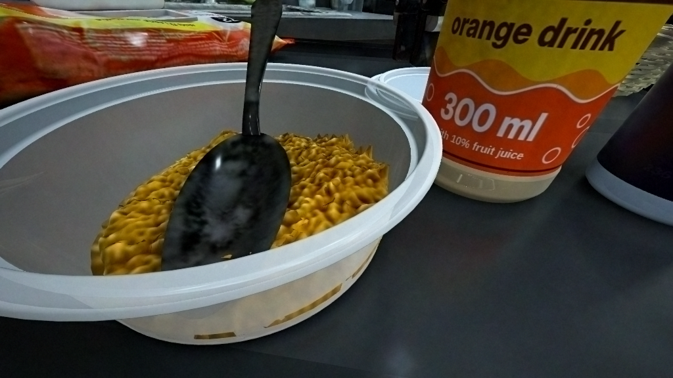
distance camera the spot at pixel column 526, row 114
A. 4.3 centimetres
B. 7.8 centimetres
B. 7.8 centimetres
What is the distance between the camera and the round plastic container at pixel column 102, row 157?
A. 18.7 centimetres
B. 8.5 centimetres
B. 8.5 centimetres
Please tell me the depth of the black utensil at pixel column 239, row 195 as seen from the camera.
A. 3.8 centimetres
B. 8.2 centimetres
B. 8.2 centimetres
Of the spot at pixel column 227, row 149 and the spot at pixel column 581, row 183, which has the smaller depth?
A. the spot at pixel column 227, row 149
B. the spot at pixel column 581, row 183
A. the spot at pixel column 227, row 149
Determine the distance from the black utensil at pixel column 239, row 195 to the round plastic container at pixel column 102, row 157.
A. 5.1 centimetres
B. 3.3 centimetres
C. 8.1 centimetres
A. 5.1 centimetres
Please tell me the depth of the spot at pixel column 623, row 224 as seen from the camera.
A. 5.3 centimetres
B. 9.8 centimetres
B. 9.8 centimetres
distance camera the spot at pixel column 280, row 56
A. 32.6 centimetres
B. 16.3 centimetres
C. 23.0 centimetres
A. 32.6 centimetres
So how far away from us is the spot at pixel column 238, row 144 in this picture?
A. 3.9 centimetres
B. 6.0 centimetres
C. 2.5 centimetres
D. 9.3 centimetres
D. 9.3 centimetres
